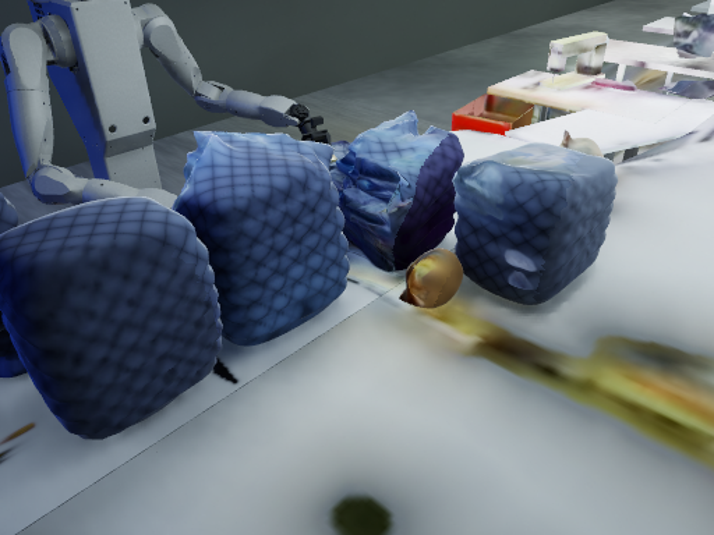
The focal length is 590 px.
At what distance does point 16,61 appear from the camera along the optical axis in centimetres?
172.2

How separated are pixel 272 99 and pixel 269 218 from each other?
3.344ft

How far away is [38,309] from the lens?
107.8cm

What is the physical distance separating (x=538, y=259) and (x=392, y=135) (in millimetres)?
648

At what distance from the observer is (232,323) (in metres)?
1.505

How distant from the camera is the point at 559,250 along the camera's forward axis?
160.6cm

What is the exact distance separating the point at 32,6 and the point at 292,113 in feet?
3.083

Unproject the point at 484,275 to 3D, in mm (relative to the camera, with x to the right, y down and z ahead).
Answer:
(380, 23, 1745)

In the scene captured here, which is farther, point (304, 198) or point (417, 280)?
point (417, 280)

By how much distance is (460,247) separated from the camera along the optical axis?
1774 mm

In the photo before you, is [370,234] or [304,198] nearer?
[304,198]

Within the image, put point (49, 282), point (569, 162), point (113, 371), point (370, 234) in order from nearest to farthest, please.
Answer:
point (49, 282)
point (113, 371)
point (569, 162)
point (370, 234)

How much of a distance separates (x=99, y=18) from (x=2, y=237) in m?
0.903

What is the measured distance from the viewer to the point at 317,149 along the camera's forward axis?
67.34 inches

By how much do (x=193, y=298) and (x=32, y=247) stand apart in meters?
0.333

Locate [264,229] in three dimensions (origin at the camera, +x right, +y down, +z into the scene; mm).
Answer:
(-224, -93, 1415)

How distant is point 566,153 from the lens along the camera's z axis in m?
1.764

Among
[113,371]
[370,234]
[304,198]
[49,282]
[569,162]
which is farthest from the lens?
[370,234]

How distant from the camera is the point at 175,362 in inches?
52.57

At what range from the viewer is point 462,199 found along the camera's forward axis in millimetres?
1683

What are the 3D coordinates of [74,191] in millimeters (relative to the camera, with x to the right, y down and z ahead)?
(-851, -229, 1763)

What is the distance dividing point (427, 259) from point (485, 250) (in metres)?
0.169

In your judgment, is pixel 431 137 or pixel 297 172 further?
pixel 431 137
